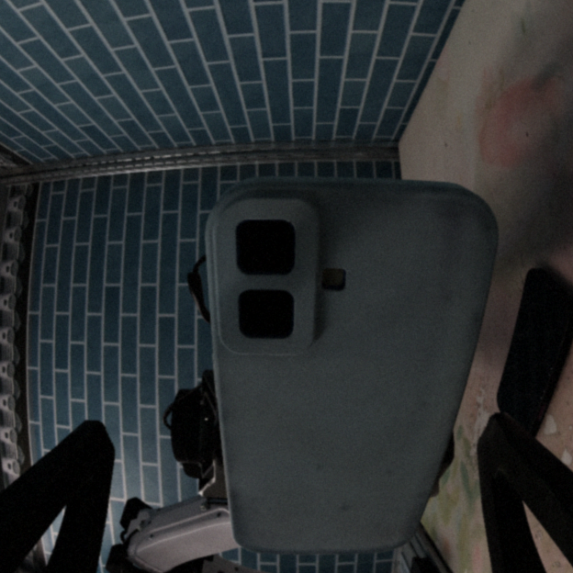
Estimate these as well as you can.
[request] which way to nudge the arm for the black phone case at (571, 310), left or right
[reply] right
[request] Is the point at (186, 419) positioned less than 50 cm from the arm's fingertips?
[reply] yes
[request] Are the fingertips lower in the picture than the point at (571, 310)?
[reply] yes
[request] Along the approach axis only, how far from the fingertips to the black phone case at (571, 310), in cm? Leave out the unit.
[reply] 15
